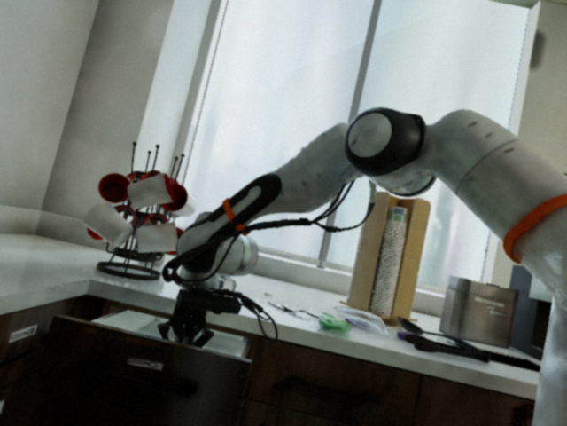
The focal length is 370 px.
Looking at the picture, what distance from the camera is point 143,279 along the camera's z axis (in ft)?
3.599

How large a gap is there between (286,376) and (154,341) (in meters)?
0.361

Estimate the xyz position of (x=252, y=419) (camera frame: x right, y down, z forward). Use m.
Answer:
(-0.076, 0.514, 0.915)

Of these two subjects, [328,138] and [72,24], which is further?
[72,24]

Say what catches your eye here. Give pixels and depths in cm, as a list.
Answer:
- mug tree [130, 256]: 109.3 cm
- metallic box [477, 312]: 135.6 cm

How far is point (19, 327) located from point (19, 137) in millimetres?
970

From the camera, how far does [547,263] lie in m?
0.392

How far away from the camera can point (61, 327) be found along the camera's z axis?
73.9 centimetres

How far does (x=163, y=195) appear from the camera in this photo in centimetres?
104.6

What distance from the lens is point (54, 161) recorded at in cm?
161.3

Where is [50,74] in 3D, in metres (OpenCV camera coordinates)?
(-0.939, -0.560, 1.481)

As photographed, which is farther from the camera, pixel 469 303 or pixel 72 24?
pixel 72 24

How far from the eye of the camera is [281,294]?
1.462 meters

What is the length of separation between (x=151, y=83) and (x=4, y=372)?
4.190ft

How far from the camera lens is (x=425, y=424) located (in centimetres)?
90.7

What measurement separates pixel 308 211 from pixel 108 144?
1.260m

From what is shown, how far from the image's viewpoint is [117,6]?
1668mm

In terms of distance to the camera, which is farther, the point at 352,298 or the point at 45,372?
the point at 352,298
